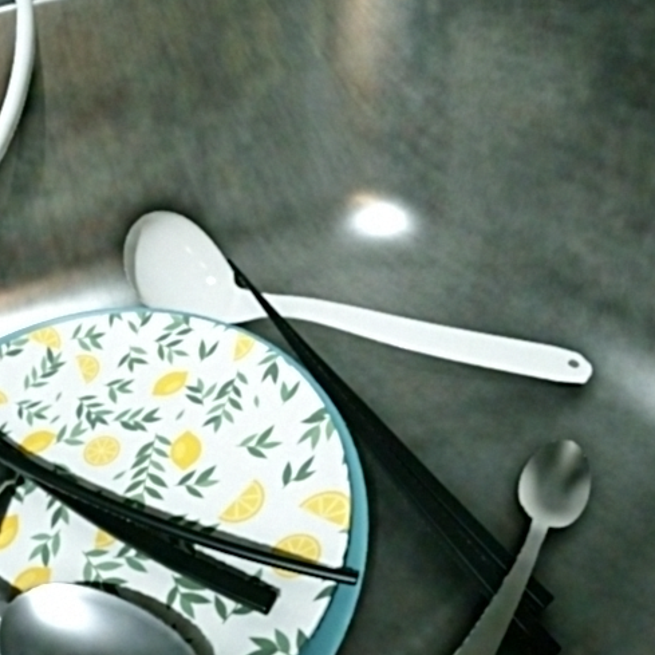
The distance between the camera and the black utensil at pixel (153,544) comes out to 128mm.
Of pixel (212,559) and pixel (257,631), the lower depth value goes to pixel (257,631).
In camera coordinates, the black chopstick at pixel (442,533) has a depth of 153mm.
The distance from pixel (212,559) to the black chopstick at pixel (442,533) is 78mm.
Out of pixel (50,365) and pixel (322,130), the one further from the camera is pixel (322,130).
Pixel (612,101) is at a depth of 190mm.
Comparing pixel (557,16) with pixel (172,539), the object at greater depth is pixel (557,16).
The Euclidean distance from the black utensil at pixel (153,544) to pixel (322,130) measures 281mm.
